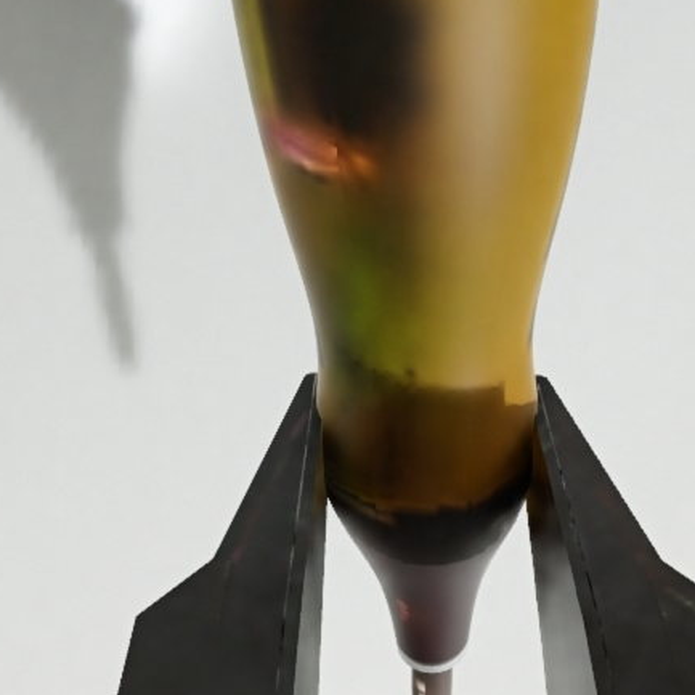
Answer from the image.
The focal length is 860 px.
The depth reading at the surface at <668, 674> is 6.1 centimeters.
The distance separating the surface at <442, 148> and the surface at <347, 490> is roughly 3.8 centimeters.
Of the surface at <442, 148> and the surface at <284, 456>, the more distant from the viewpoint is the surface at <284, 456>.
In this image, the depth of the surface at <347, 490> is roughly 8.5 centimeters.
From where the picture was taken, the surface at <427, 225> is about 6.4 centimeters away.
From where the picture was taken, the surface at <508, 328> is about 7.4 centimeters away.
